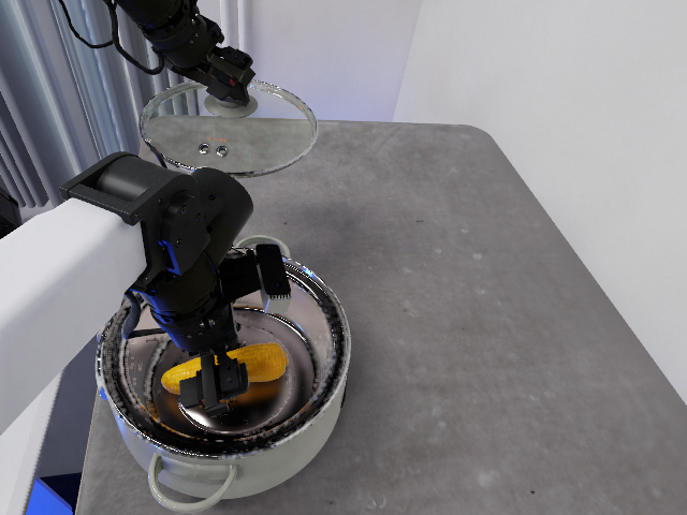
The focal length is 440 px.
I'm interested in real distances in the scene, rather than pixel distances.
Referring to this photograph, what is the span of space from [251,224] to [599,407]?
0.579 metres

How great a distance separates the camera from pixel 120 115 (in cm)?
145.3

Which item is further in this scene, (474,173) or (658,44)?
(474,173)

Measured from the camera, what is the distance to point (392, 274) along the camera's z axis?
70.1cm

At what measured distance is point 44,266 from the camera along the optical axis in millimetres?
201

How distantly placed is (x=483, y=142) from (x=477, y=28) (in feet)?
1.007

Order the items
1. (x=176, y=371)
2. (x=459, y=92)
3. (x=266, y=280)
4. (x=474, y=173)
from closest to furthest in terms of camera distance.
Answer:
(x=266, y=280)
(x=176, y=371)
(x=474, y=173)
(x=459, y=92)

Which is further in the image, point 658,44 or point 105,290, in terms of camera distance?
point 658,44

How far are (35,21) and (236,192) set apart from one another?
50.70 inches

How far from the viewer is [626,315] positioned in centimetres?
70.8

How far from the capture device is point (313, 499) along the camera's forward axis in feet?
1.531

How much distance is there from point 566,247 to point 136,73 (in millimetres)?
1316

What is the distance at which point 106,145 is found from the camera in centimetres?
152.9

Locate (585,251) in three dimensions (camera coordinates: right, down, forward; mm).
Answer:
(435, -11, 785)

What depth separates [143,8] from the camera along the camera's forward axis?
1.313 feet

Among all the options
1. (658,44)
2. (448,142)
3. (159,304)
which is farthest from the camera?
(448,142)

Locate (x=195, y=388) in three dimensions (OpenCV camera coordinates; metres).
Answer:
(-0.131, 0.117, 0.389)

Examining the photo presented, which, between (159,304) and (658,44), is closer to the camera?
(159,304)

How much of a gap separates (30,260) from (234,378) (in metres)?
0.211

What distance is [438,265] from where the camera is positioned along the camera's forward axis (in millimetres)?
729

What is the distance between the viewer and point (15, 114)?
1.378m

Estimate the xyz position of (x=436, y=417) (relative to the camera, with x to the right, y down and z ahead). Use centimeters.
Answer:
(11.6, 20.1, 54.8)

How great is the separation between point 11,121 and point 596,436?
1783 mm
